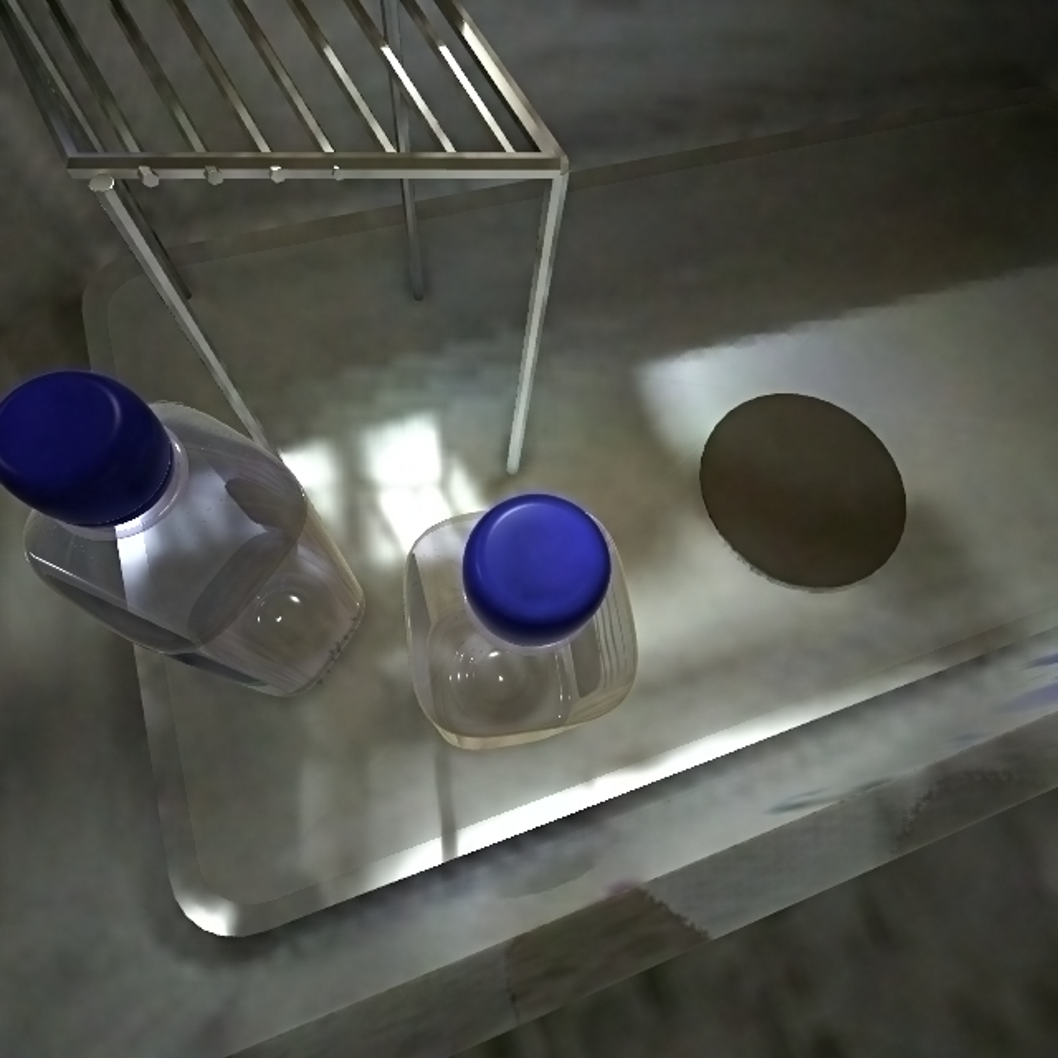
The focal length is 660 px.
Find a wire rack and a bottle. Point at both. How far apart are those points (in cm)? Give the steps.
Wire rack: at (334, 166), depth ≈ 15.7 cm
Bottle: at (185, 594), depth ≈ 16.3 cm
Offset in the image plane ≈ 11.0 cm
Depth offset = 16.3 - 15.7 = 0.6 cm
Distance = sqrt(offset in the image plane^2 + depth offset^2) = sqrt(11.0^2 + 0.6^2) = 11.0 cm
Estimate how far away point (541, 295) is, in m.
0.21
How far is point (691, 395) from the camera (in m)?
0.36
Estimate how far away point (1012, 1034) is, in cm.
7.7
